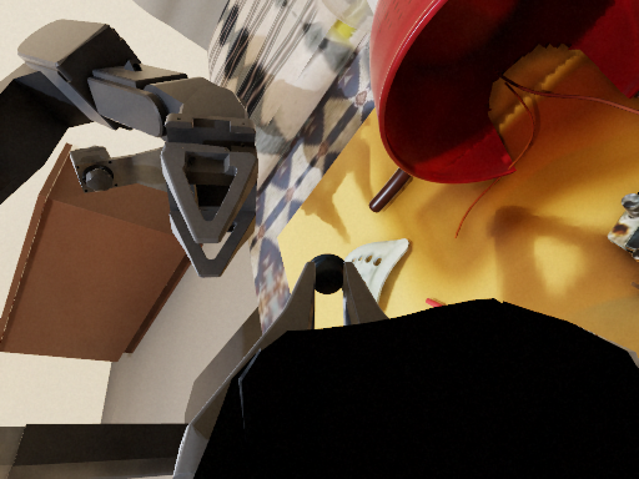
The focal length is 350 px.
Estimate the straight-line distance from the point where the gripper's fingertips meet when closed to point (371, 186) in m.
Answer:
0.183

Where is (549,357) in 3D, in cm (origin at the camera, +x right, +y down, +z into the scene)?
(1.1, 0.6, 1.6)

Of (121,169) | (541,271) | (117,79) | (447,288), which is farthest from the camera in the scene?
(117,79)

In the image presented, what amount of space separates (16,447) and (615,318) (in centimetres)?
63.3

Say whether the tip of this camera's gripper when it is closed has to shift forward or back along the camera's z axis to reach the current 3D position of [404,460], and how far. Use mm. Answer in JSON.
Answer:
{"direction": "back", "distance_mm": 114}

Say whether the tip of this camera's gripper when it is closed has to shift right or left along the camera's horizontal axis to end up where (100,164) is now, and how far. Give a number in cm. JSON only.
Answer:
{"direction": "left", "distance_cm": 16.9}

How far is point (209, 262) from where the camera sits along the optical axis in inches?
9.56

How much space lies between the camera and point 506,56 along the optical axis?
0.222 meters

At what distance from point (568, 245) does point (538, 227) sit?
17 mm

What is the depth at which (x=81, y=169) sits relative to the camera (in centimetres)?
25.8

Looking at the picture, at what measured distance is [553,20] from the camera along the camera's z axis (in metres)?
0.197

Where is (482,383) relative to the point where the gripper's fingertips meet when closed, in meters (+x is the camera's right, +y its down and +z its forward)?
(0.005, -0.005, -0.115)

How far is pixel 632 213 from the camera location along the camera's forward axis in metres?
0.148

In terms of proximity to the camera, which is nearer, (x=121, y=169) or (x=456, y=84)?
(x=456, y=84)

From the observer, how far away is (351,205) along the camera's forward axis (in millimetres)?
317

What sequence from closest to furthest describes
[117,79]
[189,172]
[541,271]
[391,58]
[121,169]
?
1. [391,58]
2. [541,271]
3. [189,172]
4. [121,169]
5. [117,79]

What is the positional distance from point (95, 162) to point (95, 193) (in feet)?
5.815

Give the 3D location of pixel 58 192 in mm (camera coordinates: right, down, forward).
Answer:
(-1209, -216, 1614)

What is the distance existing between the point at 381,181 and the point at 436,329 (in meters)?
0.285

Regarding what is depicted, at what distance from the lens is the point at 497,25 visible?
0.218 metres

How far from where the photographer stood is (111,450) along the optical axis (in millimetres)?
497

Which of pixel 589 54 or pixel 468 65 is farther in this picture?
pixel 468 65

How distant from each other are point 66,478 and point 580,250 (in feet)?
2.196

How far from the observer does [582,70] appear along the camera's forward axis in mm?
191

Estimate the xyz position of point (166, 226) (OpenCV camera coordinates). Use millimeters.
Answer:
(-828, -71, 1891)

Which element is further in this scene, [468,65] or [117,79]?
[117,79]

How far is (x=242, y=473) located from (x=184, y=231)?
0.872ft
